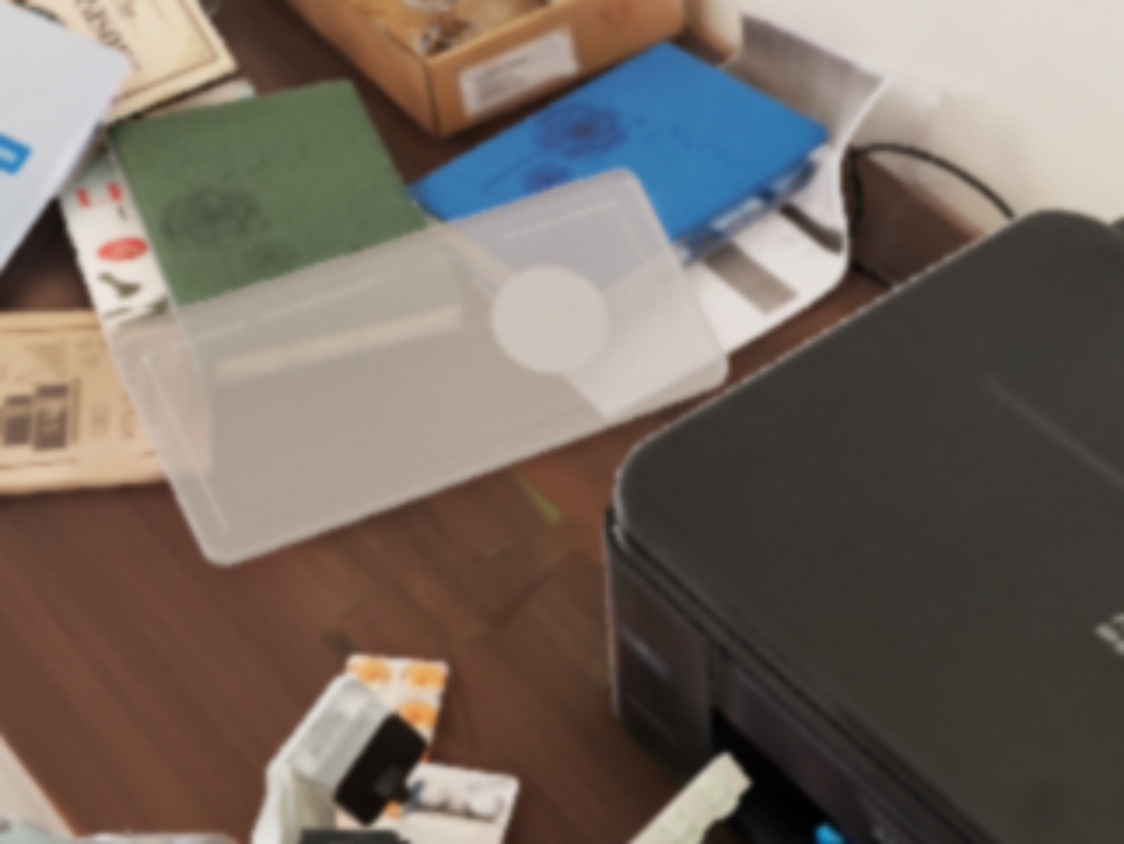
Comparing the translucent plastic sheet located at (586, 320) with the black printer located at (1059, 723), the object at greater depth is the translucent plastic sheet.
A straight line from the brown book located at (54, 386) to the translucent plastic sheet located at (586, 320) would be 28.2 cm long.
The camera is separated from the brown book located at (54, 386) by 98.2 cm.
